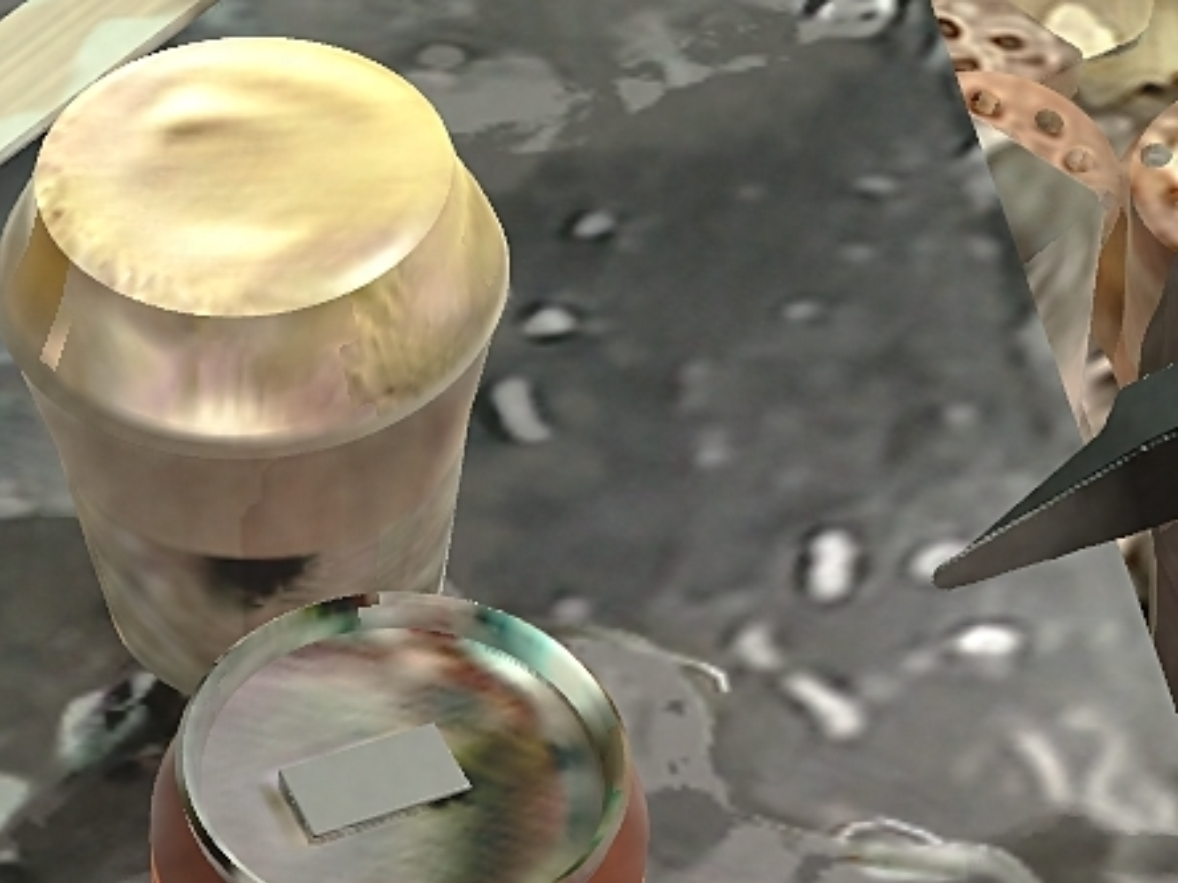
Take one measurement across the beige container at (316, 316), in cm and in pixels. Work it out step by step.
True size ~ 7.5 cm
Edge pixels: (45, 423), (506, 242)
Apparent size = sqrt((506 - 45)**2 + (423 - 242)**2) = 495 px
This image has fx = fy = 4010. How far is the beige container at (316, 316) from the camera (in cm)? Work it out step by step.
Depth = focal length * true size / apparent size = 4010 * 7.5 / 495 = 60.8 cm
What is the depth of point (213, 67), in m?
0.61
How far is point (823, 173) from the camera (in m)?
0.74
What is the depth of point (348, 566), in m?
0.62
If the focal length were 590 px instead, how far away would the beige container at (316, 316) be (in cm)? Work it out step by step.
Depth = focal length * true size / apparent size = 590 * 7.5 / 495 = 8.9 cm
